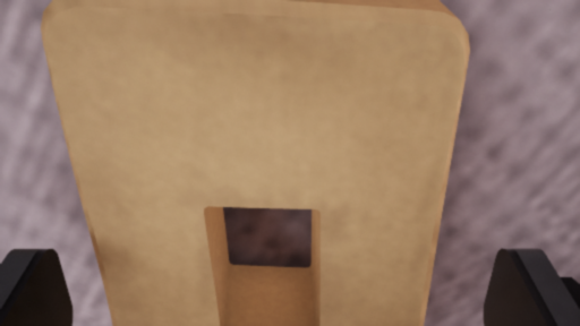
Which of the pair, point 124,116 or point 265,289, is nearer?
point 124,116

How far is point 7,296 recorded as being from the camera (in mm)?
90

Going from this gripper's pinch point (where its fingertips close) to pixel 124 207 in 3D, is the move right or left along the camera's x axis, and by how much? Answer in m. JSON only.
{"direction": "left", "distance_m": 0.030}

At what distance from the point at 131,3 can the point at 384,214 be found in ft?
0.196

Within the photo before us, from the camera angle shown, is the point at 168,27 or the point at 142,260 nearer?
the point at 168,27

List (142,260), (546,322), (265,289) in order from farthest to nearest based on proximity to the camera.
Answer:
(265,289) → (142,260) → (546,322)

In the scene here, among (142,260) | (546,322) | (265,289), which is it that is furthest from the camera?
(265,289)

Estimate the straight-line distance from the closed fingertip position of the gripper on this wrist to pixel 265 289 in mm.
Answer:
30

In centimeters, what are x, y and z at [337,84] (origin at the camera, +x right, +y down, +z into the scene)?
(0.8, -1.3, 9.2)

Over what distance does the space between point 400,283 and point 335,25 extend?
0.058m

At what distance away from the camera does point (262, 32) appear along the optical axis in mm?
87

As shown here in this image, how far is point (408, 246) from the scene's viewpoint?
110 mm

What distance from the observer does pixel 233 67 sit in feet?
0.296

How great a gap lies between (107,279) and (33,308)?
2.1 cm

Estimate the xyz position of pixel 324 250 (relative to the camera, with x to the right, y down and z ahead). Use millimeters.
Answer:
(7, 18, 111)

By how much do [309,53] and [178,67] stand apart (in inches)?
0.87

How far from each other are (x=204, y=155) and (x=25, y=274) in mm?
37

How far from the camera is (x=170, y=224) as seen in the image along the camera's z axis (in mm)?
107

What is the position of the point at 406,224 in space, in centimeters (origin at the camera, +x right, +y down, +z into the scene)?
(2.3, 1.2, 10.7)

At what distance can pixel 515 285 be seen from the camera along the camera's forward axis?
0.315 feet

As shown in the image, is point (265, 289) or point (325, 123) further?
point (265, 289)

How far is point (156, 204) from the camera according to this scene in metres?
0.105

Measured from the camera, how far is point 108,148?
98 millimetres

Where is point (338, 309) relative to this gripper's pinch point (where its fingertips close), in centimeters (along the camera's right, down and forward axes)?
(1.3, 1.2, 0.6)

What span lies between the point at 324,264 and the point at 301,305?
2.9 centimetres

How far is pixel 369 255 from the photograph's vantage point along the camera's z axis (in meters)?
0.111

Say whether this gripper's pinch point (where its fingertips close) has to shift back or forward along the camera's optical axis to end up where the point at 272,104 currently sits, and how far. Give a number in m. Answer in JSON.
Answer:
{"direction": "back", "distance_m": 0.020}
